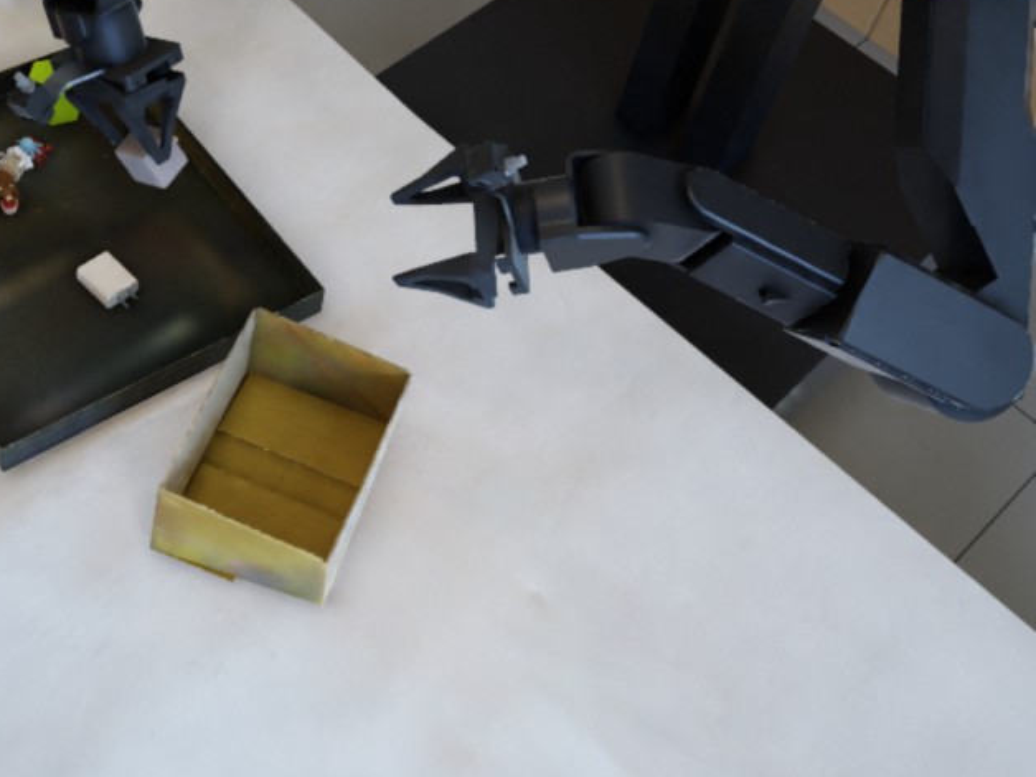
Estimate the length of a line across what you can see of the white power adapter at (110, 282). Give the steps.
Physical span ~ 4.9 cm
Edges: (89, 260), (126, 298)
Apparent span = sqrt((126 - 89)**2 + (298 - 260)**2) = 53 px
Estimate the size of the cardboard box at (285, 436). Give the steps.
Physical span ~ 21.4 cm
Edges: (227, 580), (327, 335)
Apparent span = sqrt((327 - 227)**2 + (580 - 335)**2) = 265 px
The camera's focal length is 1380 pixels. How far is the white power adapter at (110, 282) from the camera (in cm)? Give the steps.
Depth = focal length * physical span / apparent span = 1380 * 4.9 / 53 = 127.6 cm
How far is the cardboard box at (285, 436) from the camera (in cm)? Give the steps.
Depth = focal length * physical span / apparent span = 1380 * 21.4 / 265 = 111.4 cm
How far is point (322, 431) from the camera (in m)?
1.189
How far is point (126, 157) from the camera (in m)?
1.200
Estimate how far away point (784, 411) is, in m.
1.545
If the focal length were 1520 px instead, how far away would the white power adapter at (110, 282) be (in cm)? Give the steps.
Depth = focal length * physical span / apparent span = 1520 * 4.9 / 53 = 140.5 cm
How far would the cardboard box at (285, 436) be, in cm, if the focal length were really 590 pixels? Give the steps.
Depth = focal length * physical span / apparent span = 590 * 21.4 / 265 = 47.6 cm
